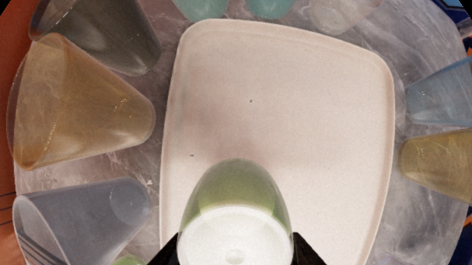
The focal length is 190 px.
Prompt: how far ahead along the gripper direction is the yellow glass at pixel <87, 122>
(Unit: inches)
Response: Approximately 0.8 in.

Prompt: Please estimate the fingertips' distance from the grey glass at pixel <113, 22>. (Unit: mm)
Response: My estimate: 168 mm.

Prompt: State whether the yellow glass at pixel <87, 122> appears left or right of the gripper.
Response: From what I can see, left.

